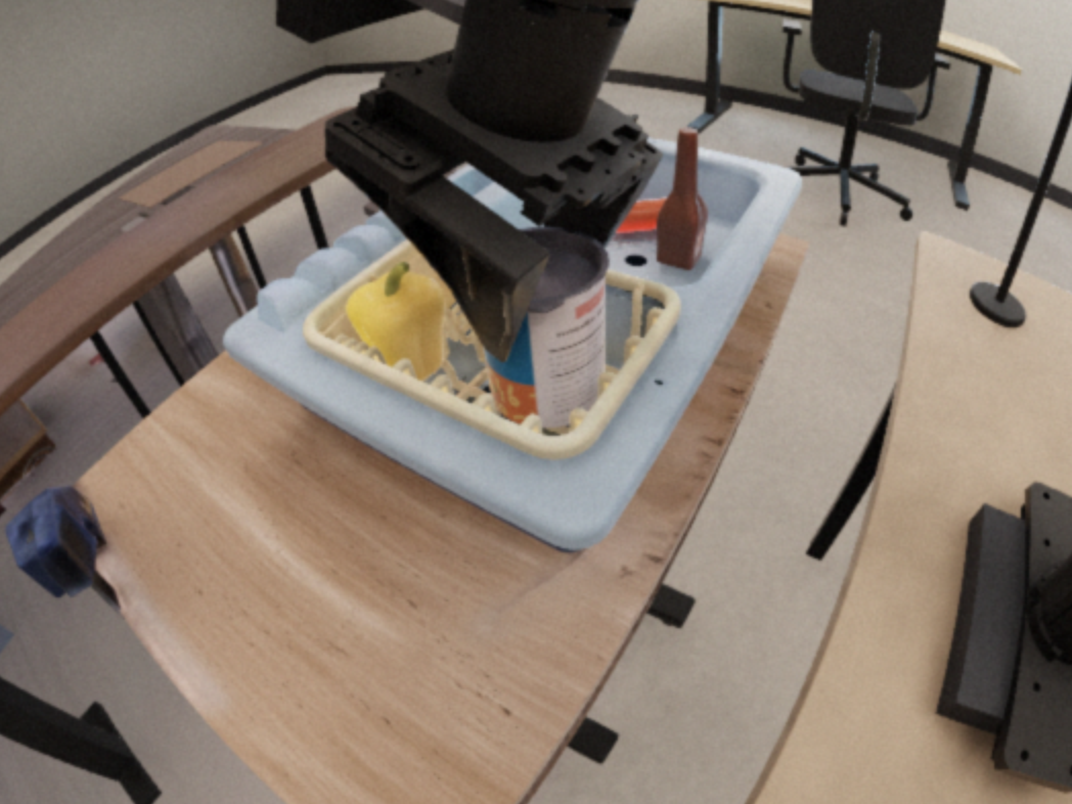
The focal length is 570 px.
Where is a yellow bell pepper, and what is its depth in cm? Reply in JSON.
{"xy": [402, 322], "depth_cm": 27.3}
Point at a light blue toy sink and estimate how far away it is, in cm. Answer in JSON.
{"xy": [506, 492], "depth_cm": 22.1}
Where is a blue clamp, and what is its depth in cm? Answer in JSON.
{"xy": [60, 530], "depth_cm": 23.4}
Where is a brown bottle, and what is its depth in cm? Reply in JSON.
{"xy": [682, 228], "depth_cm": 39.4}
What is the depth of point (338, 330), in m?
0.304
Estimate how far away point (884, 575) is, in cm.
28.1
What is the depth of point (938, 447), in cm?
34.2
